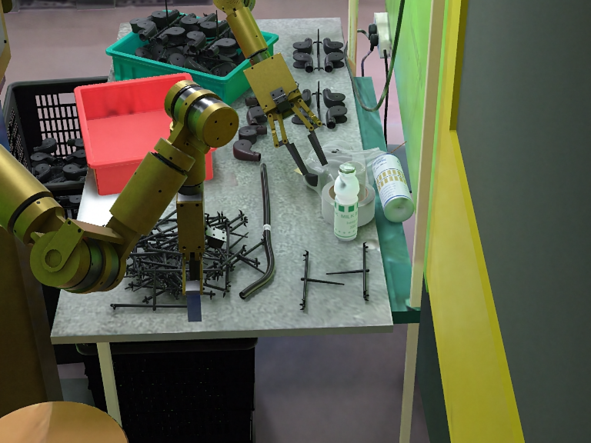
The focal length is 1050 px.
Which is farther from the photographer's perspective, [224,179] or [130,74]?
[130,74]

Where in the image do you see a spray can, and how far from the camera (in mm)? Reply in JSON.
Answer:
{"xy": [389, 174], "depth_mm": 2133}

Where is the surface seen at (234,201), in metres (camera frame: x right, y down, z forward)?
(-0.125, -0.042, 2.134)

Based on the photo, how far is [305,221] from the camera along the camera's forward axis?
2075 millimetres

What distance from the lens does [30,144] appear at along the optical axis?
301.5cm

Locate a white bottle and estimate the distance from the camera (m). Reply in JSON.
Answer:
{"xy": [346, 225], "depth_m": 1.994}

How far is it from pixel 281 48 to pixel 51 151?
0.734 meters

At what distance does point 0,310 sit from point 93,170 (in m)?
0.358

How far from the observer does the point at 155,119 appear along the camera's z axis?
7.853 feet

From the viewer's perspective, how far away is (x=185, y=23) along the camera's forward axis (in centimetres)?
253.2

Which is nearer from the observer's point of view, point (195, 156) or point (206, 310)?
point (195, 156)

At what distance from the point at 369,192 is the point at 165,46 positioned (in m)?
0.740

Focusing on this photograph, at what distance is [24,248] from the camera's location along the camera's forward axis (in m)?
2.218

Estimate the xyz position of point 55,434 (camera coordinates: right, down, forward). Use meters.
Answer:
(-0.430, 0.383, 1.876)

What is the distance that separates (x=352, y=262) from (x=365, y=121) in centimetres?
55.6

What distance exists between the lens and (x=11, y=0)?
2119 mm

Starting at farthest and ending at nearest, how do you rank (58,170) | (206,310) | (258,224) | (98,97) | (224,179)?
(58,170)
(98,97)
(224,179)
(258,224)
(206,310)

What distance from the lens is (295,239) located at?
2026 millimetres

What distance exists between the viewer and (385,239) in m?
2.054
